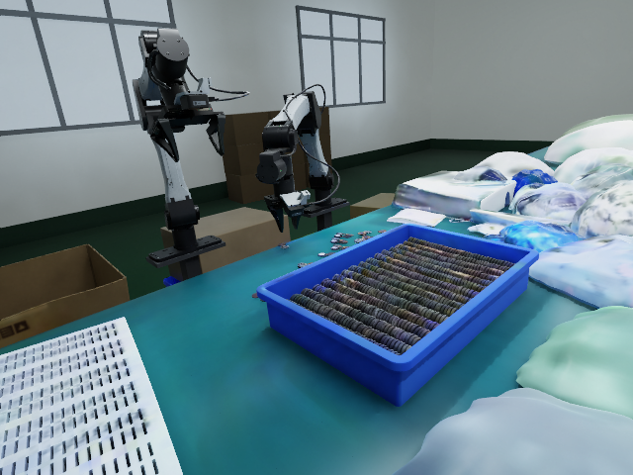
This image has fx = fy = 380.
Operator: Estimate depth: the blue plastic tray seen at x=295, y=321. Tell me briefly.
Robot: The blue plastic tray seen at x=295, y=321 has a depth from the camera of 61.9 centimeters.
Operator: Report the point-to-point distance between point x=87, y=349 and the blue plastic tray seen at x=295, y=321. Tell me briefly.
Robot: Straight-line distance, point x=87, y=349 to the blue plastic tray seen at x=295, y=321: 33.7 centimeters.
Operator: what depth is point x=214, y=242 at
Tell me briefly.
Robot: Point x=214, y=242 is at a depth of 112.3 centimeters.
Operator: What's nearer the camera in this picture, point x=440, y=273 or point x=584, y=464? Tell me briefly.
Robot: Looking at point x=440, y=273 and point x=584, y=464, what sits nearer the lens is point x=584, y=464.
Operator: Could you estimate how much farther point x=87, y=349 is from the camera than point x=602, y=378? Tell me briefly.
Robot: From the camera, point x=87, y=349 is more distant than point x=602, y=378 by 14.9 centimeters.
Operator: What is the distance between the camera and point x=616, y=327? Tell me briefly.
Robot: The camera is separated from point x=616, y=327 by 54.5 centimeters.
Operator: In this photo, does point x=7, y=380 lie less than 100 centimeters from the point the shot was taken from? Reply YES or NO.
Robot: YES
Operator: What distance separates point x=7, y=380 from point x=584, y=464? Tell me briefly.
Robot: A string stretched from point x=7, y=380 to point x=584, y=464 would measure 71.4 centimeters.
